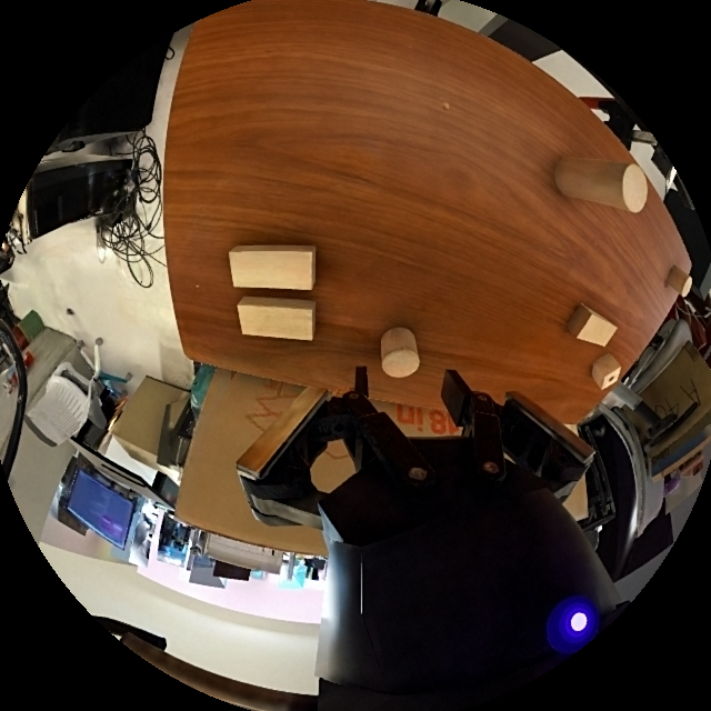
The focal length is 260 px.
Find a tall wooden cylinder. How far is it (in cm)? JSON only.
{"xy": [576, 171], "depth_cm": 9.0}
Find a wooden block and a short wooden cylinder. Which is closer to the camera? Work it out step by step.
Wooden block: pixel (293, 261), depth ≈ 15.7 cm
Short wooden cylinder: pixel (402, 347), depth ≈ 18.6 cm
Comparison: 15.7 < 18.6
Closer: wooden block
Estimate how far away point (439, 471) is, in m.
0.078
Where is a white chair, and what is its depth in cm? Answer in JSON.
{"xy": [83, 397], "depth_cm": 96.8}
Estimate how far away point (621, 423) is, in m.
0.577
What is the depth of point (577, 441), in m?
0.075
